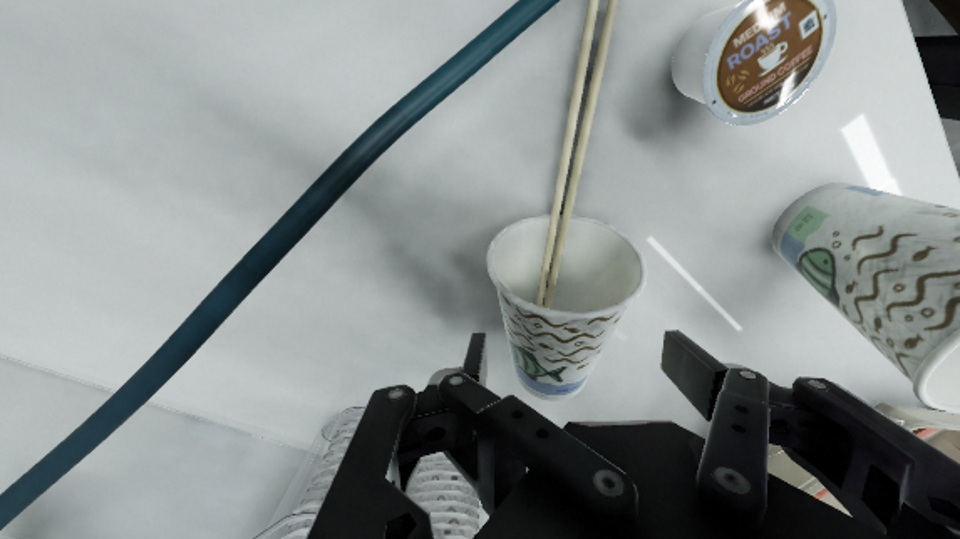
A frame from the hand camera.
### The paper cup at [602, 290] is to the right of the end effector, true? (yes/no)
yes

### The spot at pixel [345, 372] is to the right of the end effector, true? (yes/no)
no

### The spot at pixel [87, 124] is to the right of the end effector, true? (yes/no)
no

